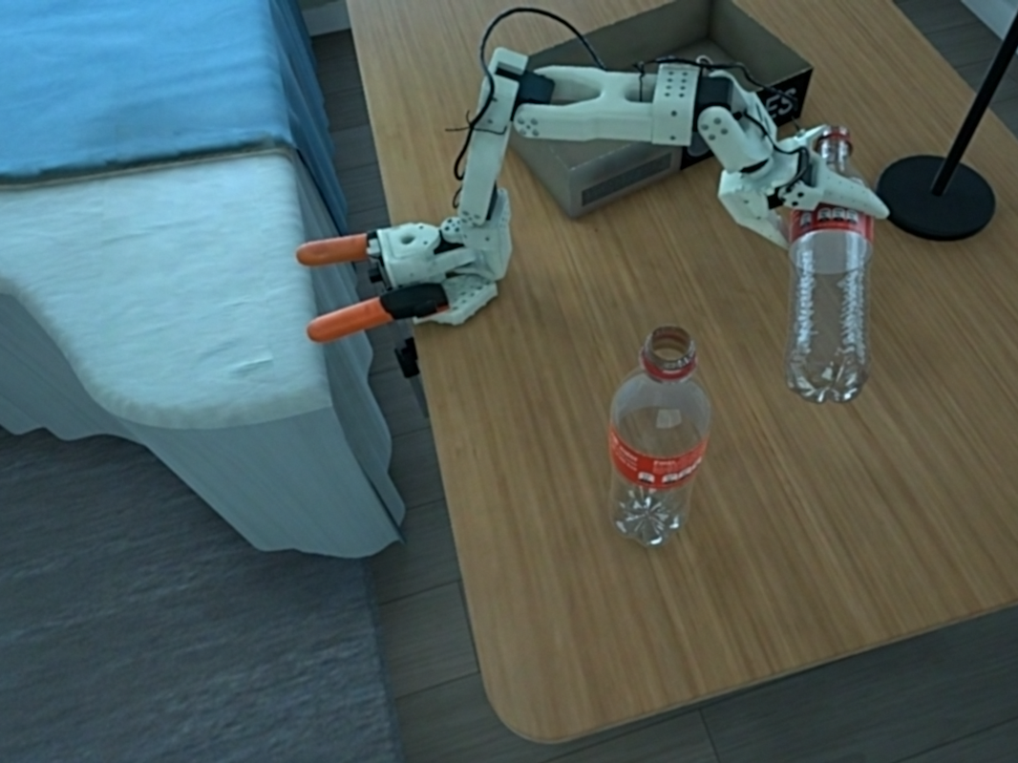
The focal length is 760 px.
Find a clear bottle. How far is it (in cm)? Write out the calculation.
Position in the image: (822, 241)
Edges: (788, 302), (869, 303)
Size in pixels = √((869 − 788)² + (303 − 302)²) = 81 px
Real size ≈ 5.9 cm
Distance = focal length × real size / size in pixels = 760 × 5.9 / 81 = 55.4 cm
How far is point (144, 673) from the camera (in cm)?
128.8
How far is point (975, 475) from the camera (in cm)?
63.3
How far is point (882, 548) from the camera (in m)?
0.602
